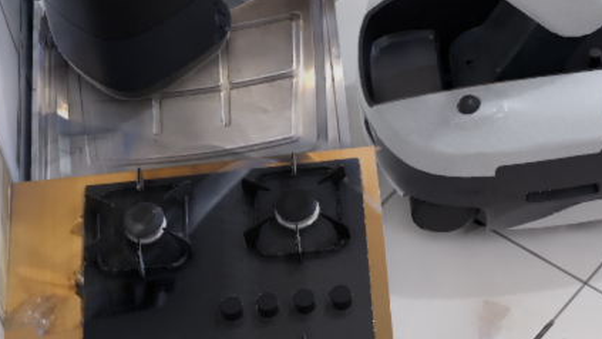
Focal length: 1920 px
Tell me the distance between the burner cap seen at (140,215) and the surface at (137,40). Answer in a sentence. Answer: The surface at (137,40) lies at a distance from the burner cap seen at (140,215) of about 1.1 feet.
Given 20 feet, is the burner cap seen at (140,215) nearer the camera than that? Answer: Yes
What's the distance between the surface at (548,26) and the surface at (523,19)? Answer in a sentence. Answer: From the surface at (548,26) to the surface at (523,19) it is 0.6 feet.
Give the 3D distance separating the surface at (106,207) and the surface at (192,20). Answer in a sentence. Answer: The distance separating the surface at (106,207) and the surface at (192,20) is roughly 1.2 feet.
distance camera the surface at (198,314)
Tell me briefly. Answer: The surface at (198,314) sits 9.5 feet from the camera.
